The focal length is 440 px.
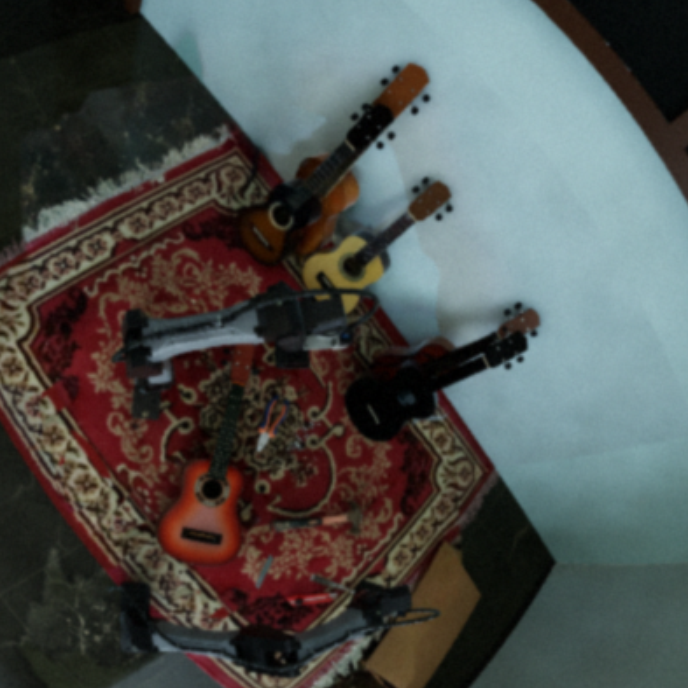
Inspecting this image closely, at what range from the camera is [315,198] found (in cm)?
110.5

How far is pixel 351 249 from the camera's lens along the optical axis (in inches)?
46.29

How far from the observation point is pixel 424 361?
121.6 cm

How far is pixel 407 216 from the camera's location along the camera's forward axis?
1058 millimetres

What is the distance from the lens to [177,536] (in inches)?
36.28

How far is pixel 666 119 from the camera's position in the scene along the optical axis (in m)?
0.583

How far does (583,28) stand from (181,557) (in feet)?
4.419

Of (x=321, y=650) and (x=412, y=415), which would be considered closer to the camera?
(x=321, y=650)

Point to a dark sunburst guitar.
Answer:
(279, 230)

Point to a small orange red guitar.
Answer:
(214,489)

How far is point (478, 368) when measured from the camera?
3.595ft

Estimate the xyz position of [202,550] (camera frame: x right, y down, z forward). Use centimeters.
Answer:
(-30.6, 50.0, 93.9)

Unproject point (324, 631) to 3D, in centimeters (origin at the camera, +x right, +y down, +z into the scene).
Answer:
(-0.9, 57.8, 77.0)

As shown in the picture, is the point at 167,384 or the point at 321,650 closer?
the point at 321,650

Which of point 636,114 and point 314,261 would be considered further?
point 314,261

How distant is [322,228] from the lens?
1191 millimetres

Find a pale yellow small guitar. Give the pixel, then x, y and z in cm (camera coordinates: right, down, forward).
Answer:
[352, 270], at (2.6, -21.1, 127.3)

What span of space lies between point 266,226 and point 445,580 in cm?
122.1

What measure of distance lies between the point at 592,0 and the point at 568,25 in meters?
0.071

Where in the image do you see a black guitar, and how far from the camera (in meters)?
[403, 393], 1.238 meters

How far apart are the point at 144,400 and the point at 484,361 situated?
840 millimetres
